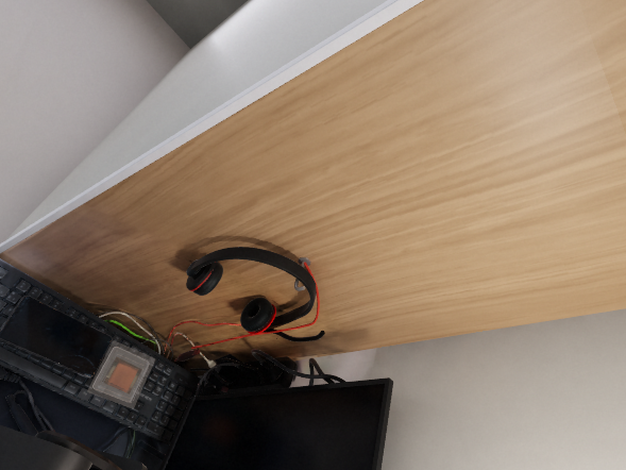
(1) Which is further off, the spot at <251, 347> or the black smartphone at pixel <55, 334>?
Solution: spot at <251, 347>
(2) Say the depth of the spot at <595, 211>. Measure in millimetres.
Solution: 422
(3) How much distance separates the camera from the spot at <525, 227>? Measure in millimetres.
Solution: 462
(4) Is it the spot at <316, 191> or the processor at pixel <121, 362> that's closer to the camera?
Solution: spot at <316, 191>
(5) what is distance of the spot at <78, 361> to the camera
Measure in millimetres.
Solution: 765
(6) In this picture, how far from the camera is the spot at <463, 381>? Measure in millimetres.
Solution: 599
